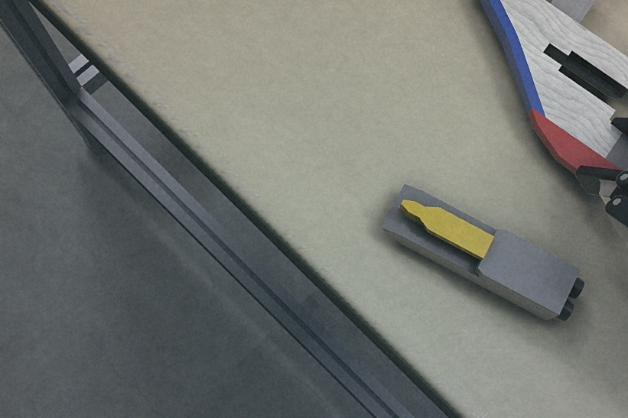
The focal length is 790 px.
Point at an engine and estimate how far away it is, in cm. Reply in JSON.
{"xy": [542, 286], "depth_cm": 48.7}
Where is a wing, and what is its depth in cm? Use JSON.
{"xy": [580, 137], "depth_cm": 51.4}
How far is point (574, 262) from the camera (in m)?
0.52
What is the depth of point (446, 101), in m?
0.53
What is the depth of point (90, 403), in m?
1.33
